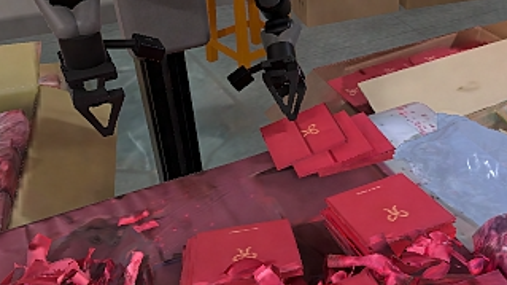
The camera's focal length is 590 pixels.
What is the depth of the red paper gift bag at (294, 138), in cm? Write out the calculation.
Actual size ≈ 13.8 cm
Edge pixels: (268, 149), (336, 122)
Apparent size = √((336 − 268)² + (149 − 122)²) = 73 px
Distance = focal length × actual size / apparent size = 590 × 13.8 / 73 = 111.5 cm
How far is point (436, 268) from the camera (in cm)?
73.1
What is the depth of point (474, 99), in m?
1.431
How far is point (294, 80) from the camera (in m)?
1.091
